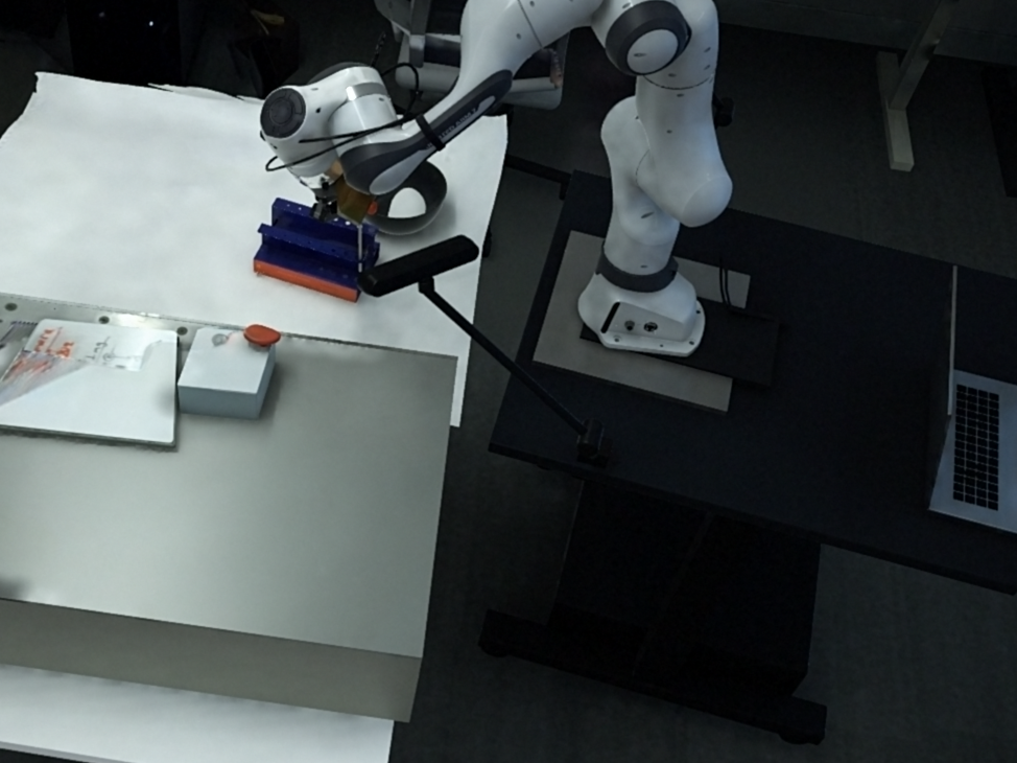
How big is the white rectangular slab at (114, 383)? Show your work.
Actual size ≈ 23.9 cm
Endpoints: (5, 373), (177, 390)
Size in the image = sqrt((177 - 5)^2 + (390 - 373)^2) = 173 px
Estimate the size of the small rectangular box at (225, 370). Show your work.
Actual size ≈ 12.6 cm
Endpoints: (216, 416), (235, 329)
Size in the image = sqrt((235 - 216)^2 + (416 - 329)^2) = 89 px
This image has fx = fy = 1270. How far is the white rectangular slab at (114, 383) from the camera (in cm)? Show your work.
Depth = focal length * actual size / size in the image = 1270 * 23.9 / 173 = 175.5 cm
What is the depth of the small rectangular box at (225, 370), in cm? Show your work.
Depth = focal length * actual size / size in the image = 1270 * 12.6 / 89 = 179.8 cm
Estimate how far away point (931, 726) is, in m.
2.782
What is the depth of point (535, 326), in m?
2.255
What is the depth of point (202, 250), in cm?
222.1
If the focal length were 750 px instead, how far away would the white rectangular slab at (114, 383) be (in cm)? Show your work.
Depth = focal length * actual size / size in the image = 750 * 23.9 / 173 = 103.6 cm
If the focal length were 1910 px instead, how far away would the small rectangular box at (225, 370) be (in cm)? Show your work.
Depth = focal length * actual size / size in the image = 1910 * 12.6 / 89 = 270.4 cm
